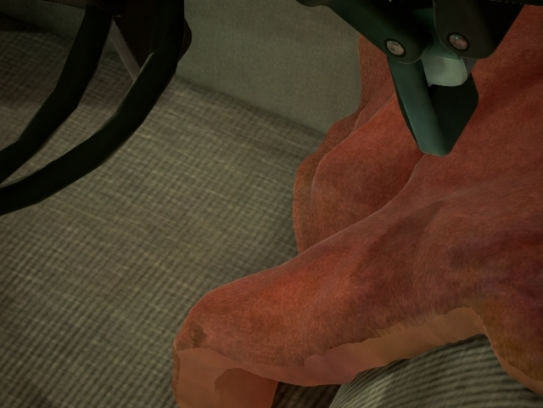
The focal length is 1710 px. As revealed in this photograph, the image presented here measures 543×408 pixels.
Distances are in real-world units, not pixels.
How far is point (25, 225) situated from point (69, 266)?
0.155ft

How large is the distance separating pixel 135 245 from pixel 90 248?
29 millimetres

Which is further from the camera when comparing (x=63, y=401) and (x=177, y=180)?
(x=177, y=180)

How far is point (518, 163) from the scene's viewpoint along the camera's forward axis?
2.601ft

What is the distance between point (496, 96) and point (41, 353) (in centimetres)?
34.5

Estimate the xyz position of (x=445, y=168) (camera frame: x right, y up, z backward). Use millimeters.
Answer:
(87, 18, -853)

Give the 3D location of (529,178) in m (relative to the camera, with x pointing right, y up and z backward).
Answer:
(0.114, 0.011, -0.757)

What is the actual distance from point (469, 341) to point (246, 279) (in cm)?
18.1

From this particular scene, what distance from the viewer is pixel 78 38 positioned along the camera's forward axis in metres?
0.272

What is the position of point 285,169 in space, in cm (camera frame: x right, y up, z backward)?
(0.9, 2.3, -115.6)

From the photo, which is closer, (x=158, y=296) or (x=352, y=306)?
(x=352, y=306)

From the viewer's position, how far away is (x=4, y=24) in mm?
1251

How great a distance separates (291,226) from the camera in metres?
1.122

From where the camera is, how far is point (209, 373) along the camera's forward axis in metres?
0.896

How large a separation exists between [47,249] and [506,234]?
1.518ft

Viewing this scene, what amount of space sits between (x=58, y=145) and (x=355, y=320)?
0.431 m

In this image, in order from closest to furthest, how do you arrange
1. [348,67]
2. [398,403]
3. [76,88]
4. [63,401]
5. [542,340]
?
1. [76,88]
2. [542,340]
3. [398,403]
4. [63,401]
5. [348,67]

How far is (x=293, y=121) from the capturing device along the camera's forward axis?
1182 millimetres

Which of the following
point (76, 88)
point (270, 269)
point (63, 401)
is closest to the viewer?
point (76, 88)

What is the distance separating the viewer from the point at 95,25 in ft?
0.890

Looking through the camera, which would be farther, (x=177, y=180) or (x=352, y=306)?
(x=177, y=180)

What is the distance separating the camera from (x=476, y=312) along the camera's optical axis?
2.336 feet

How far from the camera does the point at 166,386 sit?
1035mm
